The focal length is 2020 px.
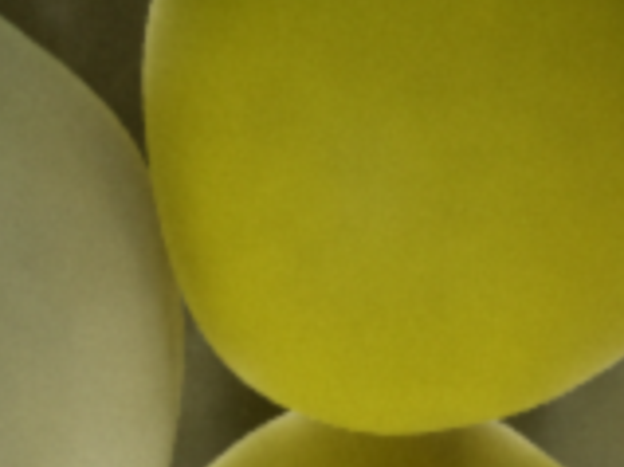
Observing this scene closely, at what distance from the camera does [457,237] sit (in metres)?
0.149

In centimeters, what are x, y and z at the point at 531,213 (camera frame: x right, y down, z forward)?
(1.6, -0.1, 15.0)

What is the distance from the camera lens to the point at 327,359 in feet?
0.515

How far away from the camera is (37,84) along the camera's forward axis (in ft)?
0.528

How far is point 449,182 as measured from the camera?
14.8cm

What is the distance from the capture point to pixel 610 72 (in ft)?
0.495

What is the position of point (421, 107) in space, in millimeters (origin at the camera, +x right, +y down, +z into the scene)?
(8, -9, 147)

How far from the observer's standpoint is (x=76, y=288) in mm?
152

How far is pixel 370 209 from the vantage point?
148 mm

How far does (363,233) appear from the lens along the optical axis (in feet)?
0.489

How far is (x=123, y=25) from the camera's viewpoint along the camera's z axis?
19.8 cm
